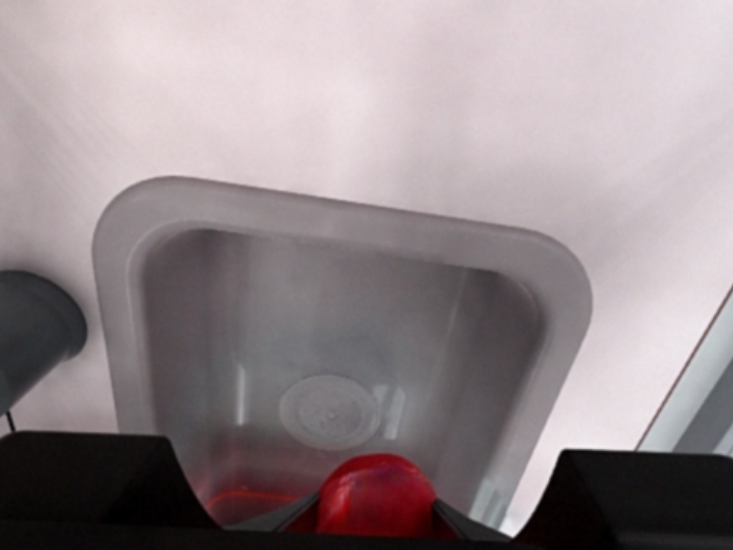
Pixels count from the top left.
What's the spatial distance between the surface at [544, 179] and the tap knob at [3, 333]? Round it. Write numbers in words.
Answer:
seven inches
What's the spatial distance between the surface at [254, 289] and the surface at [730, 61]? Round it. Write numbers in words.
Answer:
eight inches
What's the spatial distance between the surface at [480, 339] and the surface at [90, 423]? Round it. Write numbers in words.
Answer:
seven inches
What's the spatial distance between the surface at [355, 408] and the surface at [410, 489]? Round it. Write numbers in words.
Answer:
five inches
How far does the tap knob at [3, 333] lie from the point of view of this shot? Round it. Write numbers in words.
Answer:
five inches
How far does the surface at [90, 423] lie from the point of view of this shot? Round it. Write numbers in words.
Answer:
seven inches
